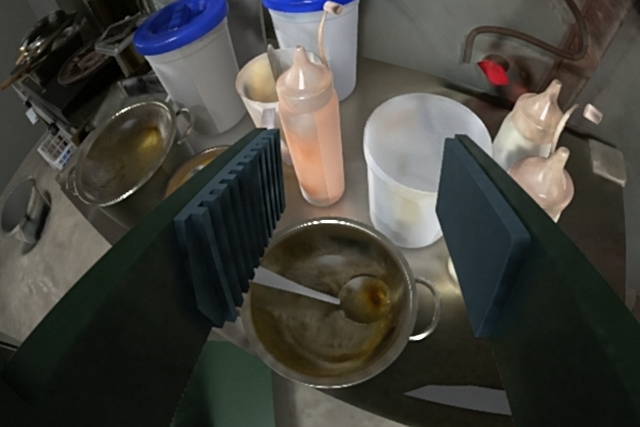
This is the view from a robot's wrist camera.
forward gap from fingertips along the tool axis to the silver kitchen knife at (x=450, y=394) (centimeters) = 10.9
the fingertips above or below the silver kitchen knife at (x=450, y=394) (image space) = above
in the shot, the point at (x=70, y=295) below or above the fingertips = below
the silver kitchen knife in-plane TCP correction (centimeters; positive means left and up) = (-11.7, -36.7)
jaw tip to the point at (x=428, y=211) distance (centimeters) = 27.5
